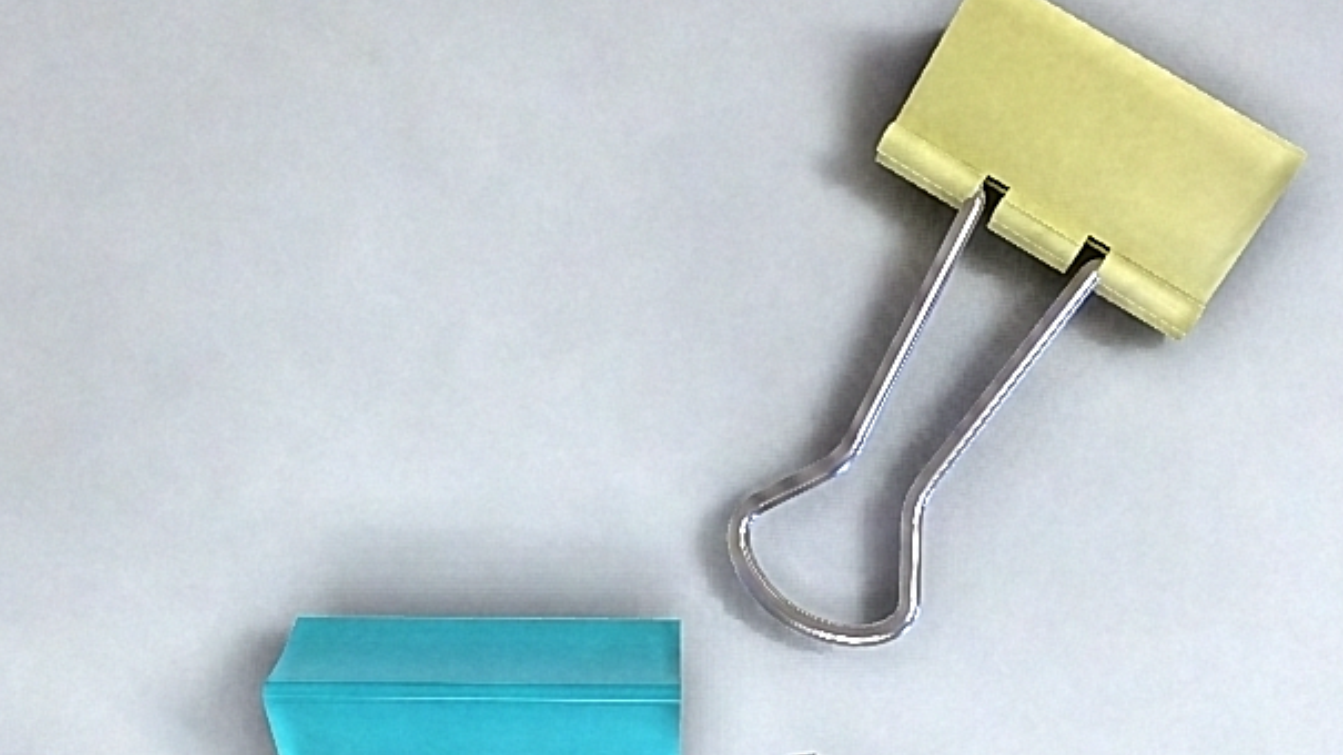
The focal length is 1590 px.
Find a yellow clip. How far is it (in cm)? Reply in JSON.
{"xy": [1064, 158], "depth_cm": 11.4}
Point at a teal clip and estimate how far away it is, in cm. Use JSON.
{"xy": [465, 749], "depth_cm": 10.3}
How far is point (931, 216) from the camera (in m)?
0.120
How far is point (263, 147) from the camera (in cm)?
12.1
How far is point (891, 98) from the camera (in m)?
0.122
